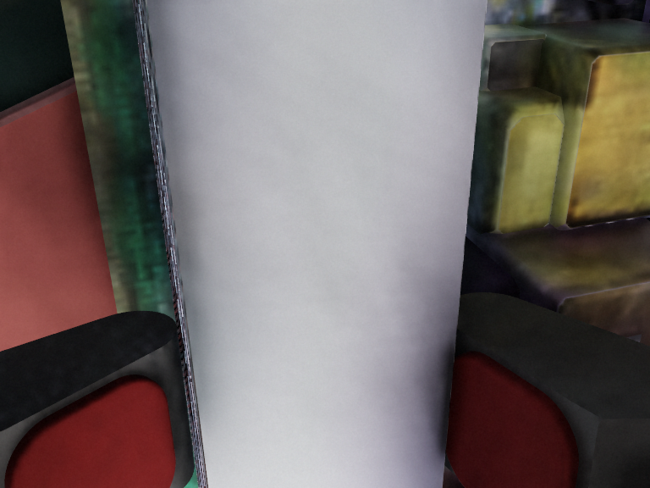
Prompt: Check which of pixel <564, 2> and pixel <581, 436> is farther from the camera. Reply in plain English.
Response: Comparing how far pixel <564, 2> and pixel <581, 436> are from the camera, the farther is pixel <564, 2>.

Prompt: Give an estimate of the distance between pixel <564, 2> and pixel <344, 124>. Round it. Reply in plain English.
Response: From pixel <564, 2> to pixel <344, 124> it is 11 centimeters.

Prompt: Tell me the distance between pixel <461, 386> and pixel <533, 478>. Round it. Reply in plain English.
Response: The distance from pixel <461, 386> to pixel <533, 478> is 2 centimeters.

Prompt: Camera-to-pixel <344, 124> range? Round it. Reply in plain English.
Response: From the lens, pixel <344, 124> is about 10 centimeters away.

Prompt: How far away from the viewer does pixel <461, 386> sit? Round it. Reply in plain English.
Response: The z-distance from the camera to pixel <461, 386> is 13 centimeters.

Prompt: What's the distance from my viewpoint to pixel <630, 252>? Round it. Reply in plain English.
Response: Pixel <630, 252> is at a depth of 15 centimeters.

Prompt: Is pixel <355, 31> at less than 22 centimeters from the camera? Write 1 for yes and 0 for no.
Response: 1

